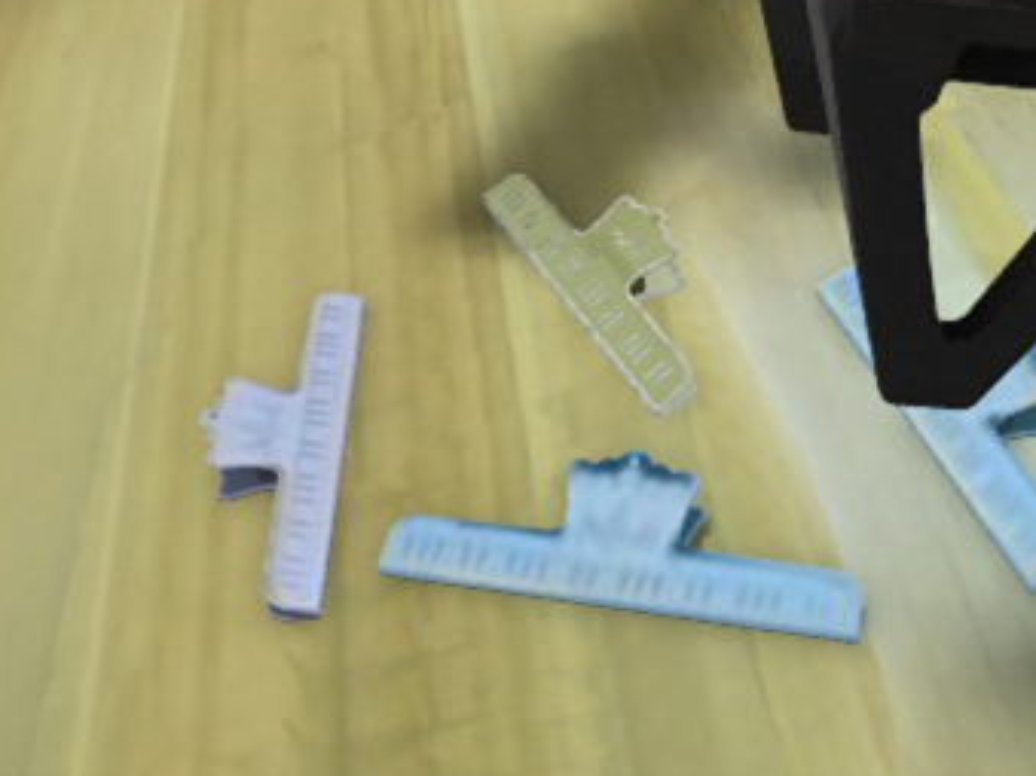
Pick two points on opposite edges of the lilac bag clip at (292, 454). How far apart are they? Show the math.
Real size ≈ 4.3 cm
Endpoints: (208, 442), (341, 461)
Size in pixels = √((341 − 208)² + (461 − 442)²) = 134 px
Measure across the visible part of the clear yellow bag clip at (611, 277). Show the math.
Real size ≈ 4.6 cm
Endpoints: (569, 311), (669, 231)
Size in pixels = √((669 − 569)² + (311 − 231)²) = 128 px
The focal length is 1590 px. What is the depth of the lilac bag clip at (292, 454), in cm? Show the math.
Depth = focal length × real size ÷ size in pixels = 1590 × 4.3 ÷ 134 = 51.0 cm
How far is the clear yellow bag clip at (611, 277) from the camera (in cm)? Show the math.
Depth = focal length × real size ÷ size in pixels = 1590 × 4.6 ÷ 128 = 57.1 cm
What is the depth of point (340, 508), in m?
0.511
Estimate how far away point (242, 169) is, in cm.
67.6
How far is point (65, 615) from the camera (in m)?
0.491
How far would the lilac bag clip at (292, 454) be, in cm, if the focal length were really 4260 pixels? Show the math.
Depth = focal length × real size ÷ size in pixels = 4260 × 4.3 ÷ 134 = 136.7 cm
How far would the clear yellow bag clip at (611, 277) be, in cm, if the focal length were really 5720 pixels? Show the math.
Depth = focal length × real size ÷ size in pixels = 5720 × 4.6 ÷ 128 = 205.6 cm
